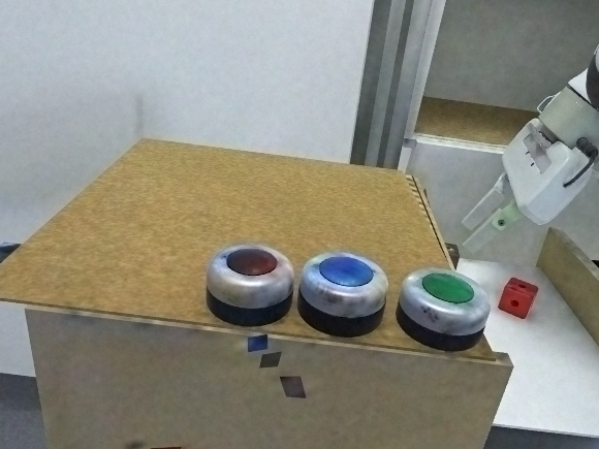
Measured in 3D, the distance from pixel <351, 379> to the red block at <524, 294> is 31.4 centimetres.
The depth of the red block at <524, 294> is 60.1 centimetres.
The green button at <446, 287> lies at a distance from the dark red button at <237, 262> of about 16.7 centimetres.
Measured in 3D, the distance from pixel <85, 417> to the blue button at <347, 278> is 25.8 centimetres.
From the camera's viewpoint, the farther of the green button at <446, 287> and pixel <276, 222> is pixel <276, 222>.
